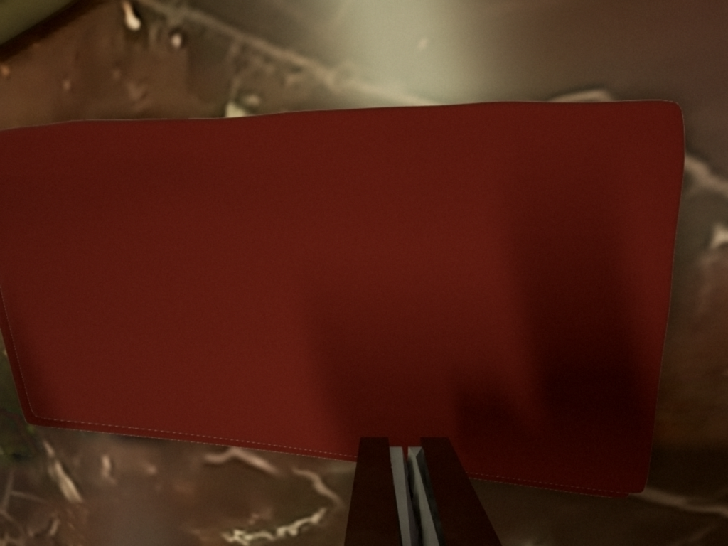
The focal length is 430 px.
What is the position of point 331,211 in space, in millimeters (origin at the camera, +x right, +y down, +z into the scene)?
(-11, -20, 140)

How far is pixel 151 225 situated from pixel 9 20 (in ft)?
0.272

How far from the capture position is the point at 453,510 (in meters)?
0.051

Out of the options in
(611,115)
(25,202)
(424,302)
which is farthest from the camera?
(25,202)

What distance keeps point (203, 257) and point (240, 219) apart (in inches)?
0.83

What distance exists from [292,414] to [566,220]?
0.117 metres

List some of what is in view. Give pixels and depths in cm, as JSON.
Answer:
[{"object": "red folded napkin", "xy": [360, 249], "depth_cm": 14.1}]

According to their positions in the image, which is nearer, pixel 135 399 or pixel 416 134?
pixel 416 134

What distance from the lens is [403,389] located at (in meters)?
0.150

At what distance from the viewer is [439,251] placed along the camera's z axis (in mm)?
136

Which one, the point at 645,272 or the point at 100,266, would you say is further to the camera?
the point at 100,266

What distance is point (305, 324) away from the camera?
152mm

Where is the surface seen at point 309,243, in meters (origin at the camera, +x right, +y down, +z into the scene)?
(-0.018, -0.010, 0.145)

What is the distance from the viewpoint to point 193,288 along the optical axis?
15.9 centimetres

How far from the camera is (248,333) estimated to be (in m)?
0.158

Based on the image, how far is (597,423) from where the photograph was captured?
13.8cm

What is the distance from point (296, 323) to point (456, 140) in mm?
81

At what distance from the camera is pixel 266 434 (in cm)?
16.8
